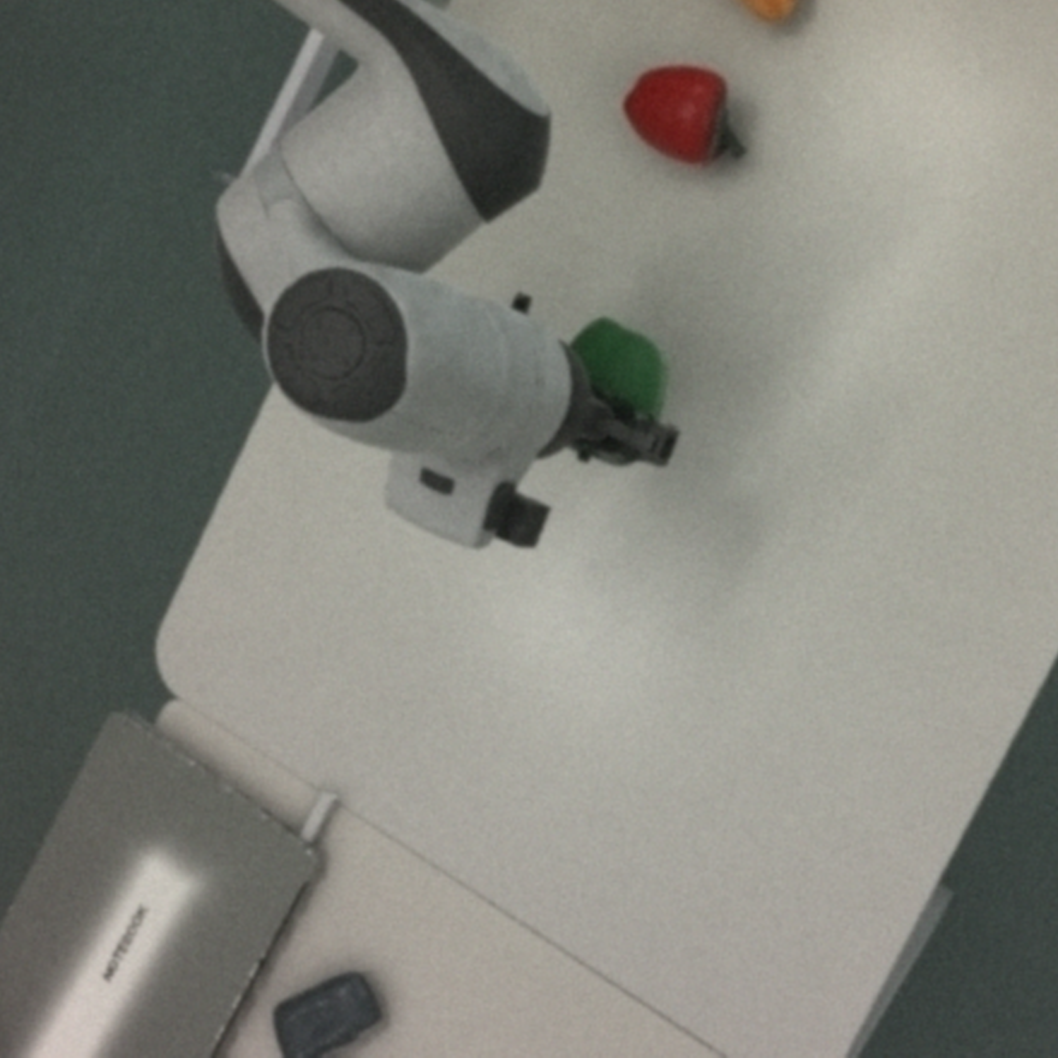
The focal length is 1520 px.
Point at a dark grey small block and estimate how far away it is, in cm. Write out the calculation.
Pixel: (337, 1027)
Opposite edges: (276, 1041), (374, 994)
Size in the image = √((374 - 276)² + (1041 - 994)²) = 109 px
True size ≈ 8.2 cm
Distance from the camera = focal length · true size / size in the image = 1520 · 8.2 / 109 = 114.3 cm
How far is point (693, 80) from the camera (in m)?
1.001
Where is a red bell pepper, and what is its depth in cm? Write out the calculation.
Pixel: (693, 102)
Opposite edges: (666, 65), (696, 167)
Size in the image = √((696 - 666)² + (167 - 65)²) = 106 px
True size ≈ 7.0 cm
Distance from the camera = focal length · true size / size in the image = 1520 · 7.0 / 106 = 100.4 cm
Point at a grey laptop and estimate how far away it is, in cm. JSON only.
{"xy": [150, 871], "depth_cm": 114.4}
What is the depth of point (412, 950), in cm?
109.6
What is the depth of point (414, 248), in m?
0.748
